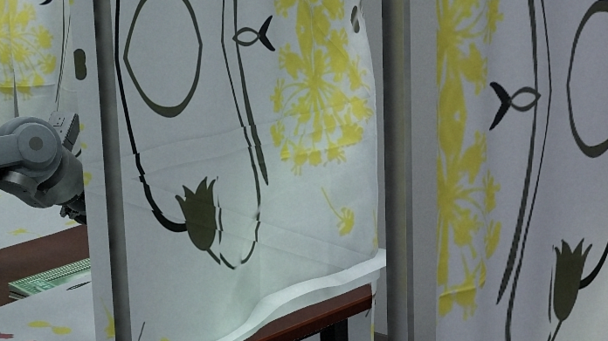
I'd like to know which is nearer the camera: the spot at pixel column 74, row 85 or the spot at pixel column 206, row 325.
Options: the spot at pixel column 74, row 85 | the spot at pixel column 206, row 325
Answer:
the spot at pixel column 206, row 325
the depth at the spot at pixel column 65, row 288?
Options: 3.29 metres | 2.31 metres
Answer:
2.31 metres
How much larger is the depth of the spot at pixel column 348, row 214 than that of the spot at pixel column 144, row 130?
Options: 0.35 metres | 0.12 metres | 0.21 metres
Answer:
0.35 metres
From this vantage point, how far off is the spot at pixel column 296, row 35?
Options: 2.09 metres | 0.79 metres | 1.28 metres
Answer:
2.09 metres
I want to know how far the spot at pixel column 65, row 67 is from the camera.
Options: 2.86 metres | 1.64 metres
Answer:
2.86 metres
